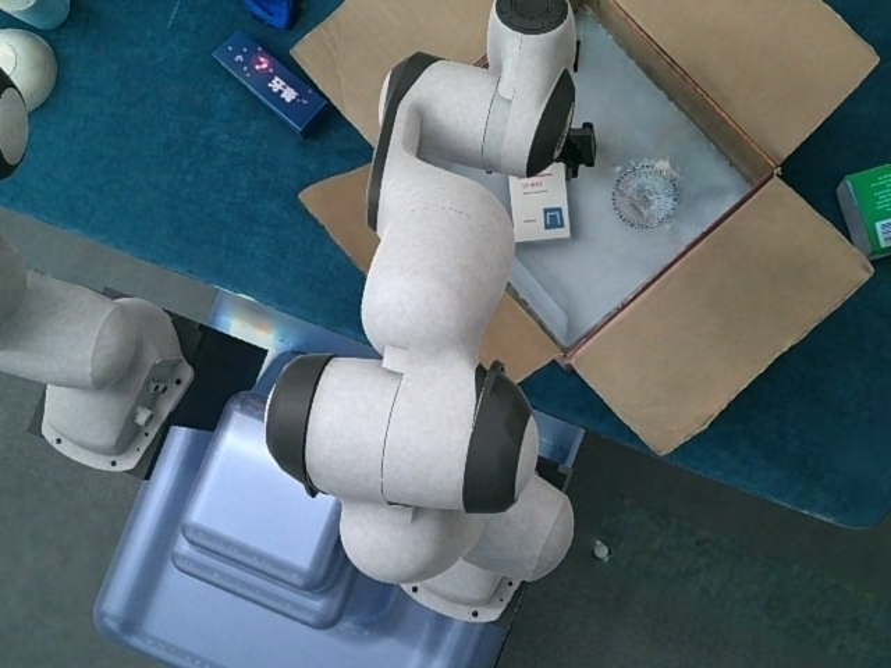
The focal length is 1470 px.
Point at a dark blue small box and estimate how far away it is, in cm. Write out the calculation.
Position in the image: (255, 74)
Endpoints: (224, 41), (320, 123)
Span in the image = √((320 - 224)² + (123 - 41)²) = 126 px
Physical span ≈ 16.4 cm
Distance from the camera = focal length · physical span / span in the image = 1470 · 16.4 / 126 = 191.3 cm
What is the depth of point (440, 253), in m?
1.14
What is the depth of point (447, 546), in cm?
121.0
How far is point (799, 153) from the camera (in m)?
1.82
